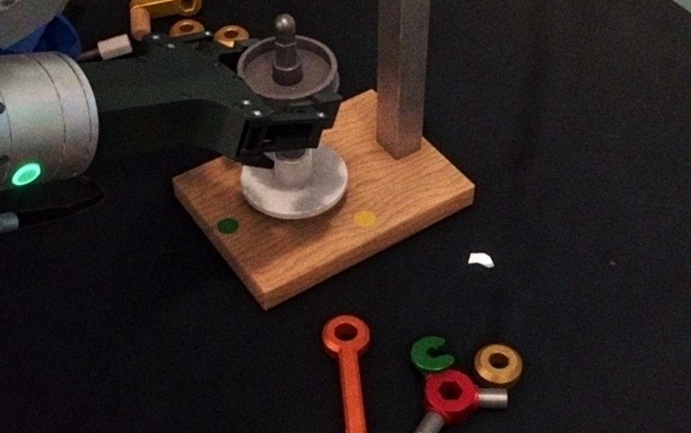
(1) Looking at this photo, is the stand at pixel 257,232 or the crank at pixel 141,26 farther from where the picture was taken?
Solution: crank
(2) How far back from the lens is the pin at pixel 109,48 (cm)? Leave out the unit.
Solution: 74.5
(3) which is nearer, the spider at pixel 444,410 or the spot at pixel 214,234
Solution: spider at pixel 444,410
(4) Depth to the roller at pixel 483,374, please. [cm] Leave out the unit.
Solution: 55.3
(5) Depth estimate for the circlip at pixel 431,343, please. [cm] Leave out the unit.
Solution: 56.1
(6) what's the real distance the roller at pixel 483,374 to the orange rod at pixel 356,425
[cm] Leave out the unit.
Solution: 7.4
